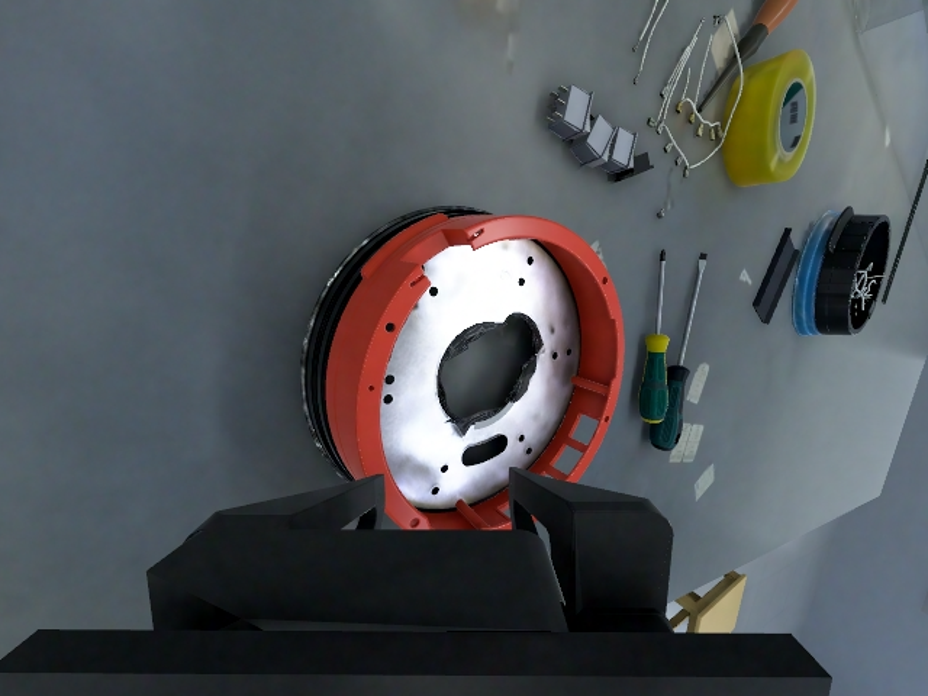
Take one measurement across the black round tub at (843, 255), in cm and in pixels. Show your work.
Physical span ≈ 21.0 cm
Edges: (825, 334), (855, 214)
Span in pixels = √((855 - 825)² + (334 - 214)²) = 124 px
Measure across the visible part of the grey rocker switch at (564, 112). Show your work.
Physical span ≈ 2.9 cm
Edges: (551, 111), (588, 115)
Span in pixels = √((588 - 551)² + (115 - 111)²) = 37 px
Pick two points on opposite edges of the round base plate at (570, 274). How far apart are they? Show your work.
Physical span ≈ 24.1 cm
Edges: (300, 367), (623, 367)
Span in pixels = 623 - 300 = 323 px
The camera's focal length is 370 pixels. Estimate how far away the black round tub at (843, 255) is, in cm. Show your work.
Depth = focal length · physical span / span in pixels = 370 · 21.0 / 124 = 62.7 cm
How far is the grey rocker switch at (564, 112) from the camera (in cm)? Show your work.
Depth = focal length · physical span / span in pixels = 370 · 2.9 / 37 = 29.0 cm
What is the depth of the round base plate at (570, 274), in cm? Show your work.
Depth = focal length · physical span / span in pixels = 370 · 24.1 / 323 = 27.6 cm
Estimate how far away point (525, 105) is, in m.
0.29
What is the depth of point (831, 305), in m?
0.64
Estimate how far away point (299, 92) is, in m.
0.20
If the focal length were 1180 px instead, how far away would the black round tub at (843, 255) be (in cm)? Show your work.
Depth = focal length · physical span / span in pixels = 1180 · 21.0 / 124 = 199.8 cm
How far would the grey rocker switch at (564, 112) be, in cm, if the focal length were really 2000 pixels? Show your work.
Depth = focal length · physical span / span in pixels = 2000 · 2.9 / 37 = 156.8 cm
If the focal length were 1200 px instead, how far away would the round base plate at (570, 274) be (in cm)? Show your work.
Depth = focal length · physical span / span in pixels = 1200 · 24.1 / 323 = 89.5 cm
